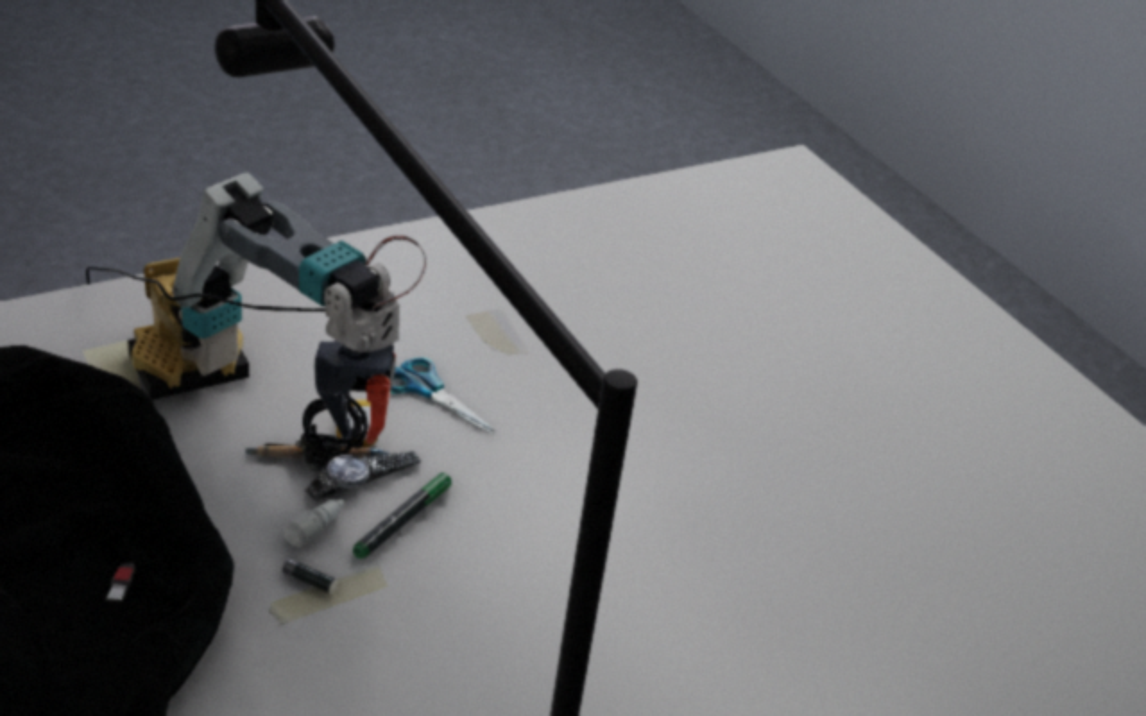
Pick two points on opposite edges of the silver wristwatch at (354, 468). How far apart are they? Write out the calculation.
Real span ≈ 9.4 cm
Edges: (308, 486), (397, 452)
Span in the image = √((397 − 308)² + (486 − 452)²) = 95 px
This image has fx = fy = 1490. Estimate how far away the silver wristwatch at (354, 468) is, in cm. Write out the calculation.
Depth = focal length × real span ÷ span in the image = 1490 × 9.4 ÷ 95 = 147.4 cm
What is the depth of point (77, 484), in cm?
131.9
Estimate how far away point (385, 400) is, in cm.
128.6
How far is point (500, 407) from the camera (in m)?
1.50
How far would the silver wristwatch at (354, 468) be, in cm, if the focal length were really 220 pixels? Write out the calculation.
Depth = focal length × real span ÷ span in the image = 220 × 9.4 ÷ 95 = 21.8 cm
